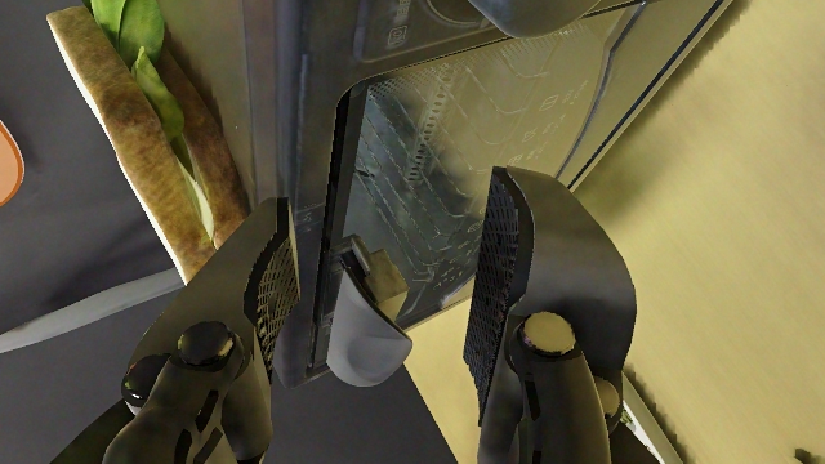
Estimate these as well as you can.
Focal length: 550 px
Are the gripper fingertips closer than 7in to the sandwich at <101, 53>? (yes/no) Yes.
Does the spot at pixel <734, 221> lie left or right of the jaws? Right.
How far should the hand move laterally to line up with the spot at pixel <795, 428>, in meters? Right 0.193m.
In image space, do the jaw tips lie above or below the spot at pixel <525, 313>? Above.
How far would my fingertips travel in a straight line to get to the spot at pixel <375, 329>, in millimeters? 80mm.
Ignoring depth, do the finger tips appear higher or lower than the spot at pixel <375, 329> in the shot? Higher.
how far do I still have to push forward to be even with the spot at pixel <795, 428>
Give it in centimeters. 3.0cm.
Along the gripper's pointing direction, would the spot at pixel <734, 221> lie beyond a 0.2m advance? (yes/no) No.
